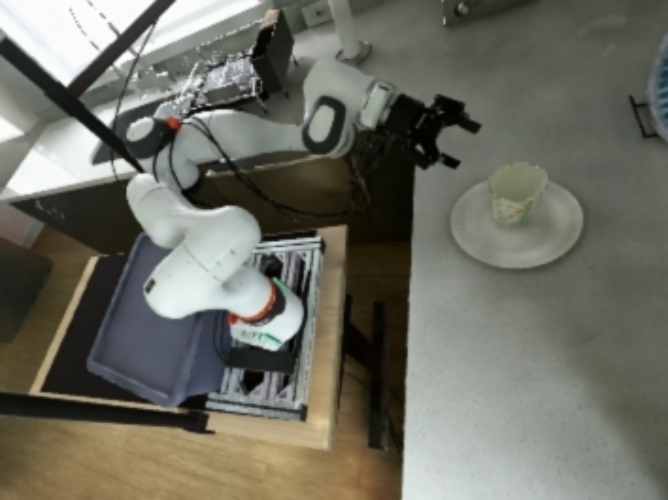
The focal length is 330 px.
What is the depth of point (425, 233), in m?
0.76
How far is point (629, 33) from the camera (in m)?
0.78
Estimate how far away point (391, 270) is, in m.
1.74
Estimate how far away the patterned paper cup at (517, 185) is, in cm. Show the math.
Actual span ≈ 12.1 cm
Edge pixels: (517, 162), (517, 224)
Span in the image = 224 - 162 = 62 px
Distance from the camera = focal length * actual span / span in the image = 330 * 12.1 / 62 = 64.4 cm
